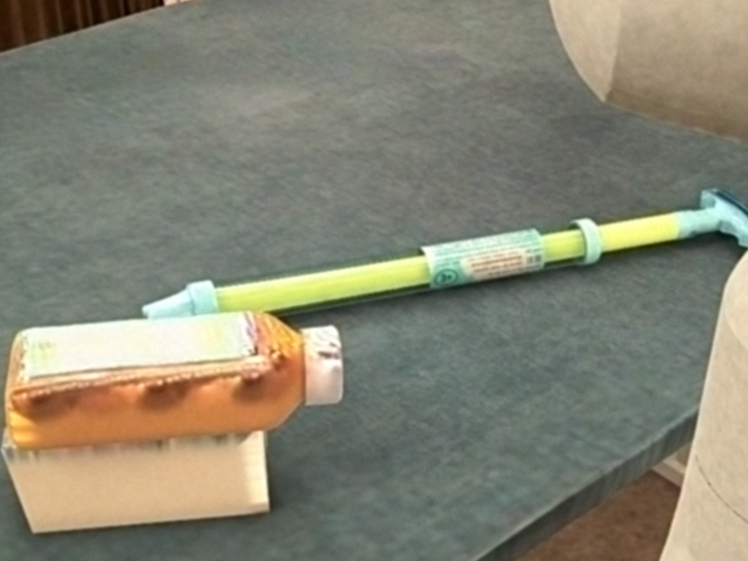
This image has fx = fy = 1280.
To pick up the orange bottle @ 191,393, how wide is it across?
62 mm.
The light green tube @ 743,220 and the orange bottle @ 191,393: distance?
445 mm.
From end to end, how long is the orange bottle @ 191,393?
141 mm.
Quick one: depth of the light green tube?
884 mm.
